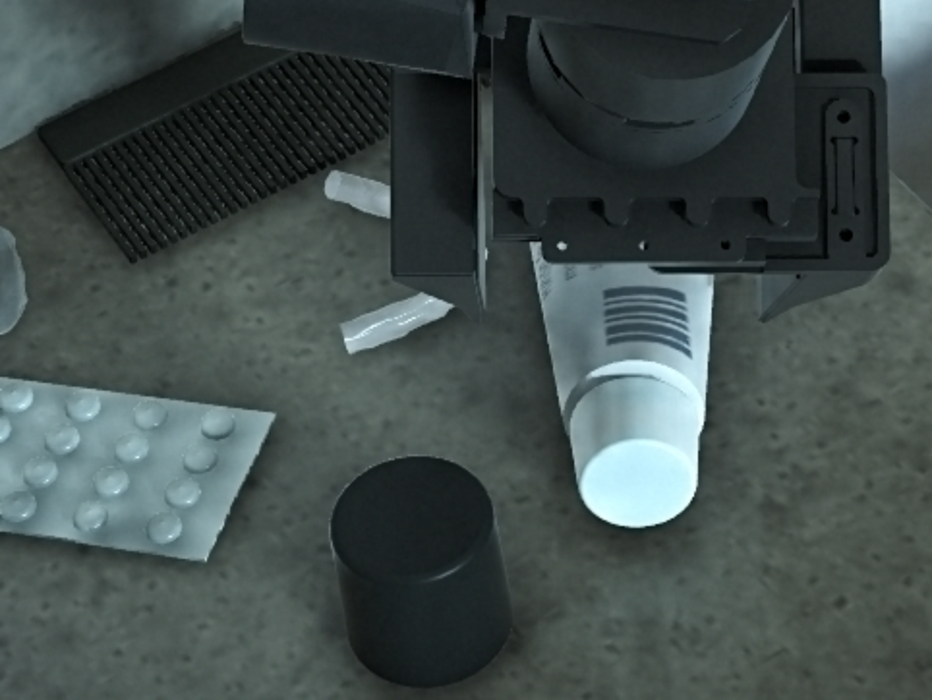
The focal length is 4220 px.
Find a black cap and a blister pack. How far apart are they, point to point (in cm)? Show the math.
Black cap: at (449, 577), depth ~ 104.0 cm
Blister pack: at (78, 480), depth ~ 112.2 cm
Difference in the image plane ~ 10.4 cm
Depth difference = 112.2 - 104.0 = 8.2 cm
Total distance = sqrt(difference in the image plane**2 + depth difference**2) = sqrt(10.4**2 + 8.2**2) = 13.2 cm
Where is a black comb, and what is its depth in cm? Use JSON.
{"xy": [145, 111], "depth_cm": 121.0}
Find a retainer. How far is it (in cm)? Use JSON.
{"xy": [360, 335], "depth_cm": 114.3}
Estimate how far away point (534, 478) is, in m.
1.114
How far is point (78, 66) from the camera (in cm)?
120.7
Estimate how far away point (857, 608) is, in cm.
107.7
